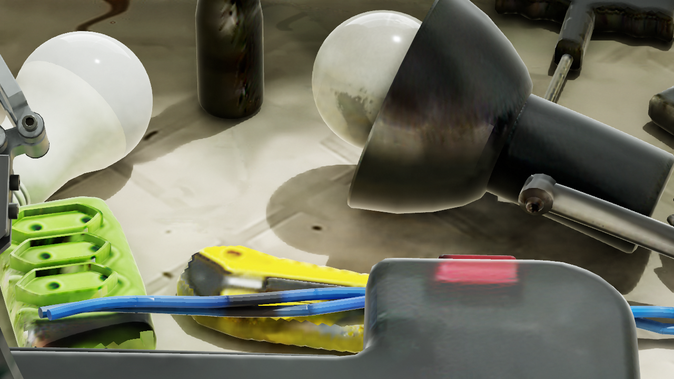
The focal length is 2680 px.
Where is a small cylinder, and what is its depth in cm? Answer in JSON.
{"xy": [239, 80], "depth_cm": 115.2}
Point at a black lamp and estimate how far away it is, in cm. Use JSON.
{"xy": [561, 167], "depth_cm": 106.7}
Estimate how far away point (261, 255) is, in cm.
106.6
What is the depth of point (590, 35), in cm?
120.8
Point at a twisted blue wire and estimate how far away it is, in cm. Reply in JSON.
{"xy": [245, 300], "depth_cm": 102.1}
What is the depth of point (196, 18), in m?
1.145
